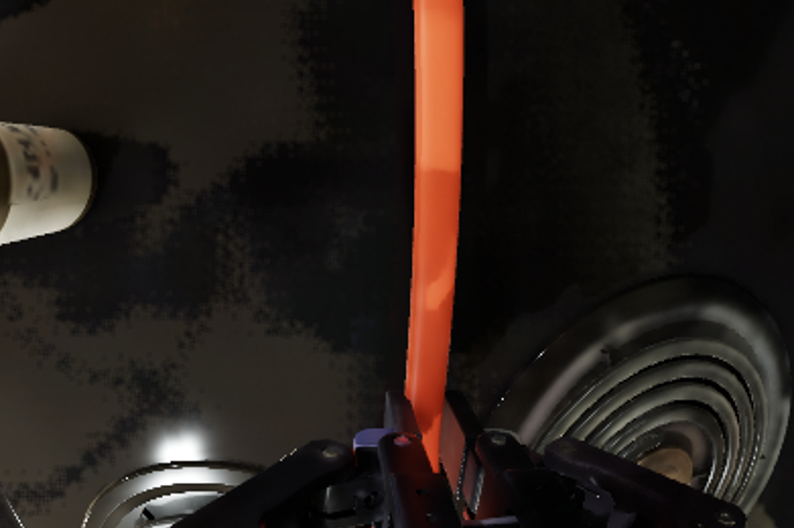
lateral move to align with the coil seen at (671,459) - right 13.3 cm
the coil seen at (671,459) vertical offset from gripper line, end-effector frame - down 4.0 cm
